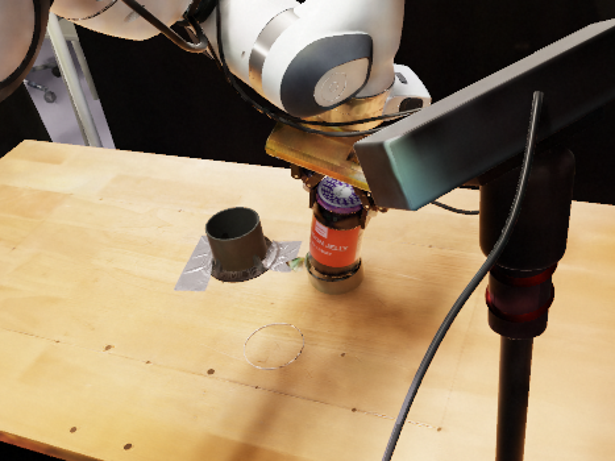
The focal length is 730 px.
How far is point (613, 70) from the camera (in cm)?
40.3
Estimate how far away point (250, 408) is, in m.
0.869
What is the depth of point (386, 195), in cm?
37.5
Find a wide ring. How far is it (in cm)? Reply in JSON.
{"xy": [345, 285], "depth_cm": 99.7}
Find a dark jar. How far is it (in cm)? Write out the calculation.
Pixel: (341, 239)
Opposite edges: (309, 237), (361, 241)
Apparent size = √((361 - 309)² + (241 - 237)²) = 52 px
Actual size ≈ 6.9 cm
Distance = focal length · actual size / apparent size = 730 · 6.9 / 52 = 96.9 cm
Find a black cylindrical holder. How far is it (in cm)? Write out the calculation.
Pixel: (242, 260)
Opposite edges: (225, 209), (241, 281)
Apparent size = √((241 - 225)² + (281 - 209)²) = 74 px
Actual size ≈ 11.2 cm
Distance = focal length · actual size / apparent size = 730 · 11.2 / 74 = 110.5 cm
